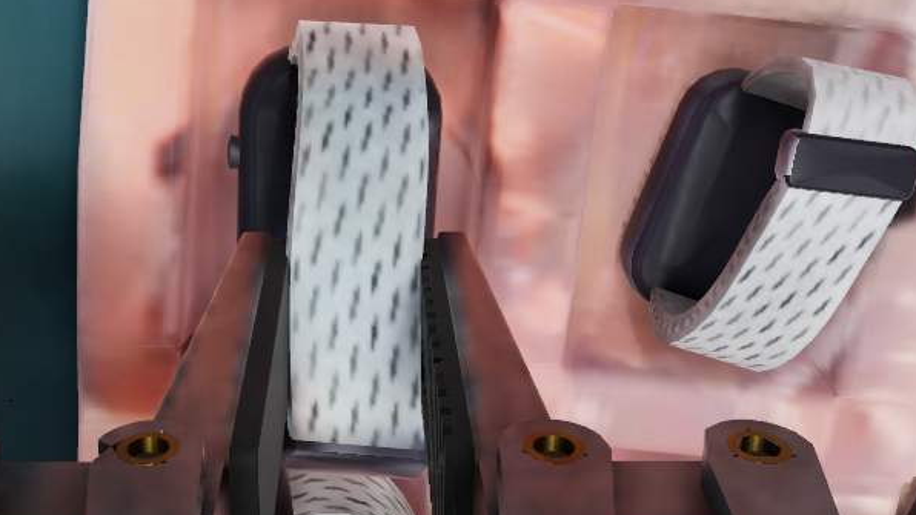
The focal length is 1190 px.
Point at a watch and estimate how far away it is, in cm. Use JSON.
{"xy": [846, 152], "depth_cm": 19.6}
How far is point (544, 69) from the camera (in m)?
0.217
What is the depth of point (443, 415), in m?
0.129
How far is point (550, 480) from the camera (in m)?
0.107
